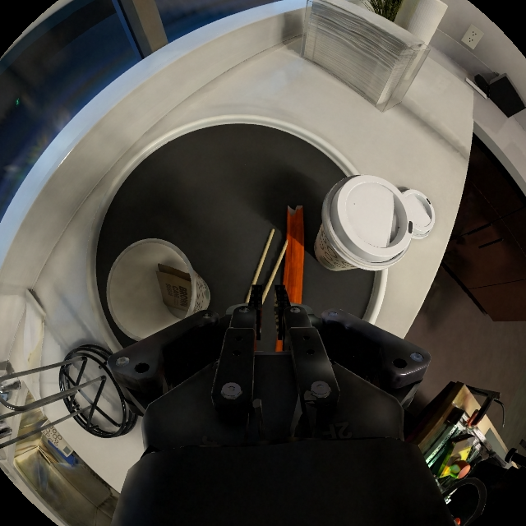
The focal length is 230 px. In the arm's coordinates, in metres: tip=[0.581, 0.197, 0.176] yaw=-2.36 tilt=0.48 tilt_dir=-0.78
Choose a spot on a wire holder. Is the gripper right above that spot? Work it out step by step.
Wire holder: pixel (90, 348)
Where the gripper would land: (266, 301)
Error right in the image ~ -0.272 m
Error up in the image ~ -0.087 m
Image right, in the arm's axes = (cos(yaw), sin(yaw)) = (cos(-2.36), sin(-2.36)) = (-0.710, -0.704)
Image up, in the arm's axes = (-sin(yaw), cos(yaw)) = (0.704, -0.710)
Move = error right * image right + error up * image up = -0.272 * (-0.710, -0.704) + (-0.087) * (0.704, -0.710) = (0.132, 0.253) m
Goal = tip + move = (0.581, 0.197) + (0.132, 0.253) = (0.713, 0.450) m
Length of the move = sqrt(0.132**2 + 0.253**2) = 0.285 m
Lined up (within 0.02 m)? 0.285 >= 0.02, so no
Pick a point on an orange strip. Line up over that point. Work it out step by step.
Orange strip: pixel (290, 277)
Where the gripper would land: (266, 301)
Error right in the image ~ 0.030 m
Error up in the image ~ 0.028 m
Image right, in the arm's axes = (cos(yaw), sin(yaw)) = (cos(-2.36), sin(-2.36)) = (-0.710, -0.704)
Image up, in the arm's axes = (-sin(yaw), cos(yaw)) = (0.704, -0.710)
Move = error right * image right + error up * image up = 0.030 * (-0.710, -0.704) + 0.028 * (0.704, -0.710) = (-0.002, -0.041) m
Goal = tip + move = (0.581, 0.197) + (-0.002, -0.041) = (0.579, 0.156) m
Length of the move = sqrt((-0.002)**2 + (-0.041)**2) = 0.041 m
Already lined up (within 0.02 m)? 0.041 >= 0.02, so no
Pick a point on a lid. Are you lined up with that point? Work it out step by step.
Lid: pixel (378, 214)
Where the gripper would land: (266, 301)
Error right in the image ~ 0.093 m
Error up in the image ~ 0.067 m
Image right, in the arm's axes = (cos(yaw), sin(yaw)) = (cos(-2.36), sin(-2.36)) = (-0.710, -0.704)
Image up, in the arm's axes = (-sin(yaw), cos(yaw)) = (0.704, -0.710)
Move = error right * image right + error up * image up = 0.093 * (-0.710, -0.704) + 0.067 * (0.704, -0.710) = (-0.019, -0.113) m
Goal = tip + move = (0.581, 0.197) + (-0.019, -0.113) = (0.562, 0.084) m
Length of the move = sqrt((-0.019)**2 + (-0.113)**2) = 0.115 m
Lined up (within 0.02 m)? 0.115 >= 0.02, so no
